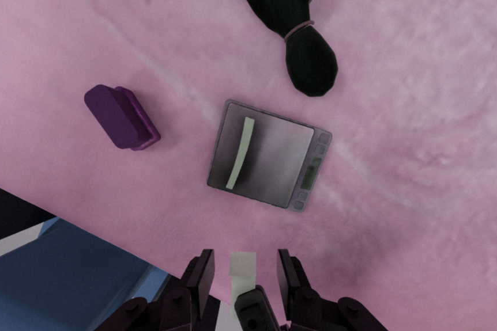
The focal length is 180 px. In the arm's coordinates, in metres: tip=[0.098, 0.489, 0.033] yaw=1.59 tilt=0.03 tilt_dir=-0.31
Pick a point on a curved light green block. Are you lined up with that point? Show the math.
Curved light green block: at (244, 137)
Going straight down, the gripper lands at: (245, 255)
Error right in the picture ≈ -0.003 m
Error up in the picture ≈ 0.087 m
Picture right, in the arm's axes = (cos(yaw), sin(yaw)) = (cos(1.59), sin(1.59)) = (-0.019, 1.000)
Picture up, in the arm's axes = (-sin(yaw), cos(yaw)) = (-1.000, -0.019)
Move = error right × picture right + error up × picture up = -0.003 × (-0.019, 1.000) + 0.087 × (-1.000, -0.019) = (-0.087, -0.005) m
New position = tip + move = (0.098, 0.489) + (-0.087, -0.005) = (0.011, 0.484) m
Distance to move = √((-0.087)² + (-0.005)²) = 0.087 m
Lined up (within 0.02 m)? 0.087 ≥ 0.02, so no
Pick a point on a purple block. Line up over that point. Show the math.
Purple block: at (128, 118)
Going straight down, the gripper lands at: (245, 255)
Error right in the picture ≈ -0.116 m
Error up in the picture ≈ 0.104 m
Picture right, in the arm's axes = (cos(yaw), sin(yaw)) = (cos(1.59), sin(1.59)) = (-0.019, 1.000)
Picture up, in the arm's axes = (-sin(yaw), cos(yaw)) = (-1.000, -0.019)
Move = error right × picture right + error up × picture up = -0.116 × (-0.019, 1.000) + 0.104 × (-1.000, -0.019) = (-0.102, -0.118) m
New position = tip + move = (0.098, 0.489) + (-0.102, -0.118) = (-0.004, 0.371) m
Distance to move = √((-0.102)² + (-0.118)²) = 0.156 m
Already lined up (within 0.02 m)? 0.156 ≥ 0.02, so no
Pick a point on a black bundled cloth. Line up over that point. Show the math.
Black bundled cloth: at (309, 76)
Going straight down, the gripper lands at: (245, 255)
Error right in the picture ≈ 0.059 m
Error up in the picture ≈ 0.144 m
Picture right, in the arm's axes = (cos(yaw), sin(yaw)) = (cos(1.59), sin(1.59)) = (-0.019, 1.000)
Picture up, in the arm's axes = (-sin(yaw), cos(yaw)) = (-1.000, -0.019)
Move = error right × picture right + error up × picture up = 0.059 × (-0.019, 1.000) + 0.144 × (-1.000, -0.019) = (-0.145, 0.056) m
New position = tip + move = (0.098, 0.489) + (-0.145, 0.056) = (-0.047, 0.545) m
Distance to move = √((-0.145)² + 0.056²) = 0.155 m
Already lined up (within 0.02 m)? 0.155 ≥ 0.02, so no
